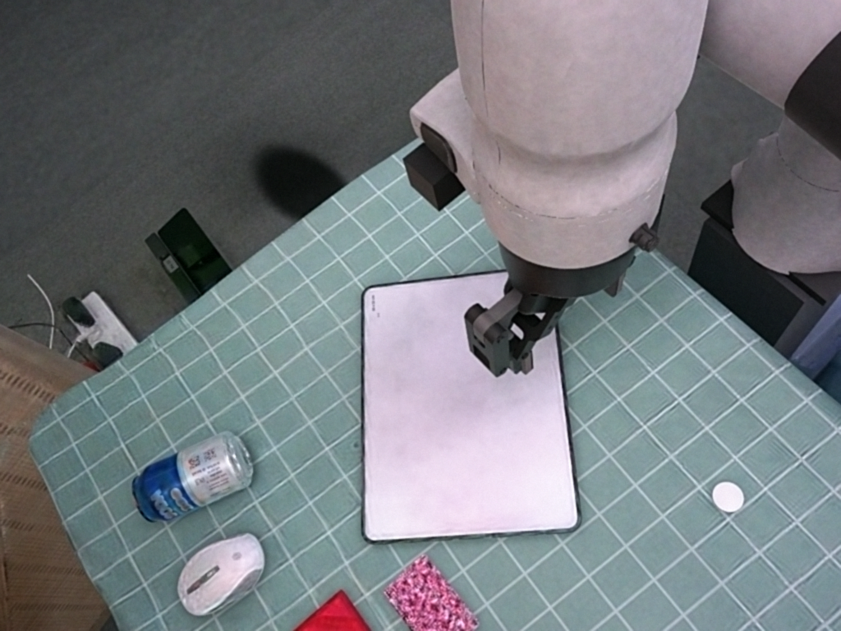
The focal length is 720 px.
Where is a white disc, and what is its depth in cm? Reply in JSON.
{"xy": [729, 500], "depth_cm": 70.5}
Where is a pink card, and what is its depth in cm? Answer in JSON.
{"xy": [431, 594], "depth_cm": 72.2}
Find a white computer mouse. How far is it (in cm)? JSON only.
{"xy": [228, 581], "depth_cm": 73.4}
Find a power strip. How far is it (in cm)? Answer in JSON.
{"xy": [94, 332], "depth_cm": 177.4}
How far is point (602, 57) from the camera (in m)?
0.220
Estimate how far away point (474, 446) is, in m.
0.772
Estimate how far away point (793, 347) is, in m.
1.085
